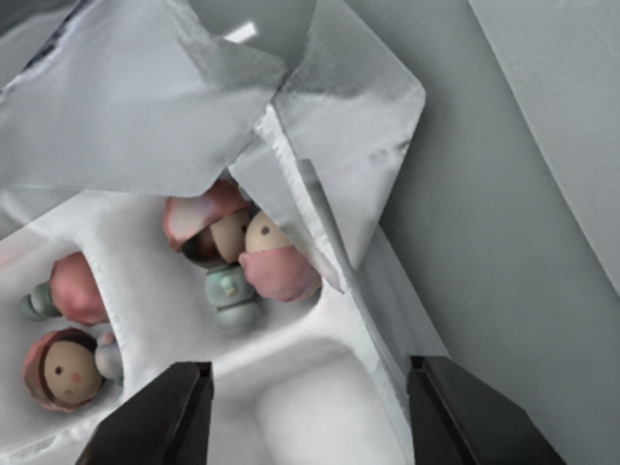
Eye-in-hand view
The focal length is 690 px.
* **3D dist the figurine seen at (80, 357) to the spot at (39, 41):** 0.085 m
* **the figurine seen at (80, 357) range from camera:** 0.157 m
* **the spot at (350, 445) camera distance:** 0.144 m
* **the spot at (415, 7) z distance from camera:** 0.144 m
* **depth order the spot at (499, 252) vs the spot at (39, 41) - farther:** The spot at (39, 41)
